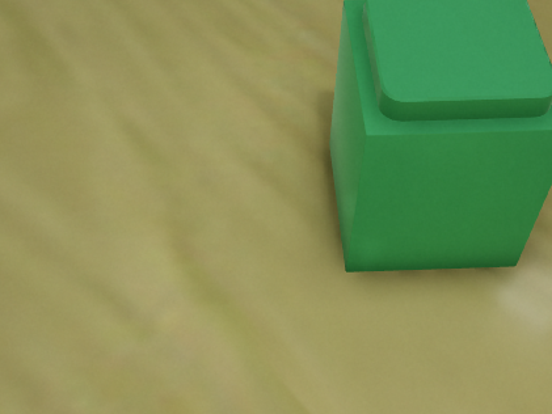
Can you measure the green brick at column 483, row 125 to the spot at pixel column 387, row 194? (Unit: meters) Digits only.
0.020
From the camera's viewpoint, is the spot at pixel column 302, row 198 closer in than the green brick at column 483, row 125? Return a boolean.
false
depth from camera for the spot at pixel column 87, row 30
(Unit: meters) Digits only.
0.195
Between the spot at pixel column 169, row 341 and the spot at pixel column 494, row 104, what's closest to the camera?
spot at pixel column 494, row 104
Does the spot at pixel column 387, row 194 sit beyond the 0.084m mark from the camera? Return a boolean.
true
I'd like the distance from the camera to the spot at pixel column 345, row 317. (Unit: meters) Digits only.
0.150
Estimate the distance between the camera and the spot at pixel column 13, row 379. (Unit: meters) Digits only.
0.142
